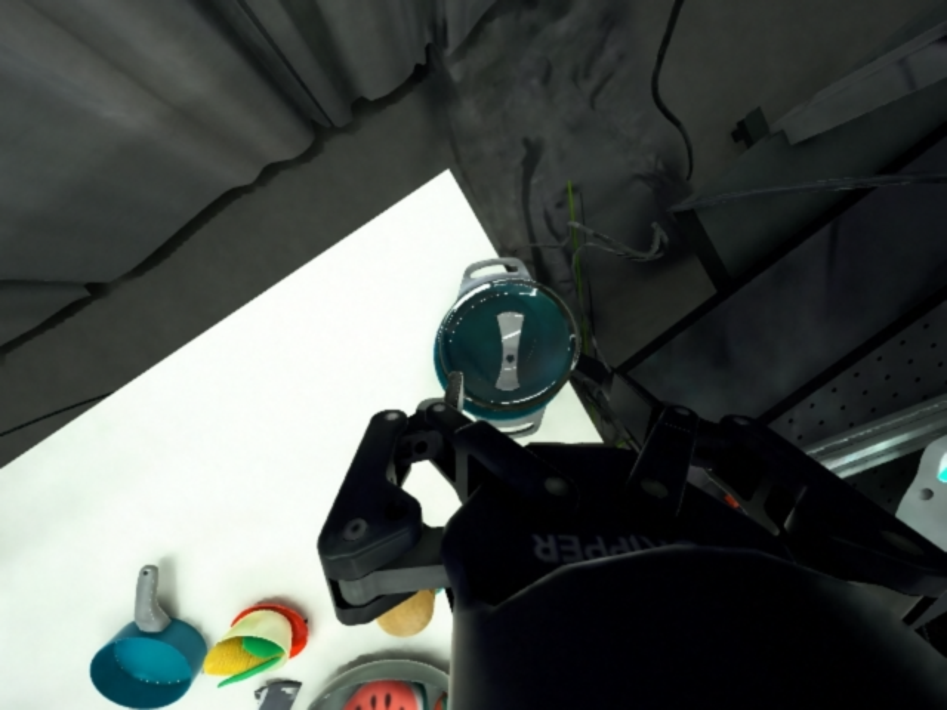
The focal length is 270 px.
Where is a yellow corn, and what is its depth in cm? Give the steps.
Position in the image: (234, 658)
Opposite edges: (232, 636), (252, 675)
Size in the image = sqrt((252 - 232)**2 + (675 - 636)**2) = 44 px
Physical size ~ 4.7 cm
Distance = focal length * physical size / size in the image = 270 * 4.7 / 44 = 28.8 cm
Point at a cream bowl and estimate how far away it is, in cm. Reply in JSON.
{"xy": [265, 624], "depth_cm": 32.2}
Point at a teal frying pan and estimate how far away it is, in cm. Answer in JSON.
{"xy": [150, 657], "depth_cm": 35.8}
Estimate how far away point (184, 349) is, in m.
0.28
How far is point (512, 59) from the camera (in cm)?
88.8
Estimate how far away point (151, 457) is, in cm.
30.4
